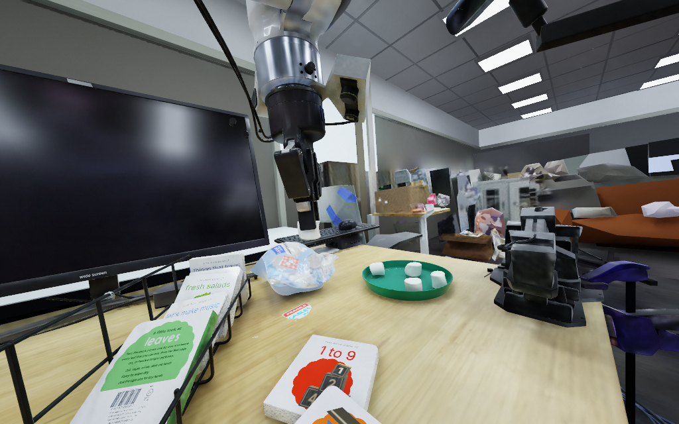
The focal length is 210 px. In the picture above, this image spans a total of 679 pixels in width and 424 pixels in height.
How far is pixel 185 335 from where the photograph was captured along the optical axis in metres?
0.222

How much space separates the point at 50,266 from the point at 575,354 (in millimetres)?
816

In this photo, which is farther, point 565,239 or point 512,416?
point 565,239

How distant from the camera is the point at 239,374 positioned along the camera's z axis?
242 millimetres

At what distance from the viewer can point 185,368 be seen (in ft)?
0.642

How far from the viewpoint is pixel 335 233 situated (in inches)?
30.96

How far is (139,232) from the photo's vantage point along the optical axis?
0.477 metres

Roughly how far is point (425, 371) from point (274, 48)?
1.309 feet

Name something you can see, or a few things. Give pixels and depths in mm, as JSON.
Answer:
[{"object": "black wire basket rack", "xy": [24, 403], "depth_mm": 145}]

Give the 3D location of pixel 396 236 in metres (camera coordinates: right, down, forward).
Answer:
(0.327, 0.143, 1.219)

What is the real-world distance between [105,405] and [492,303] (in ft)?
1.596

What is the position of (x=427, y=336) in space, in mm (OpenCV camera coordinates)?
(117, 167, 282)

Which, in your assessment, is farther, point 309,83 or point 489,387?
point 309,83

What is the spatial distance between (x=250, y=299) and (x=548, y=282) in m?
0.478

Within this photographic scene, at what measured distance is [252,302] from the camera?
0.419m

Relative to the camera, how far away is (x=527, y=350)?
247 millimetres

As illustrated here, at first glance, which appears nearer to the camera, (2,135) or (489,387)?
(489,387)

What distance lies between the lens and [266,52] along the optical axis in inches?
9.76
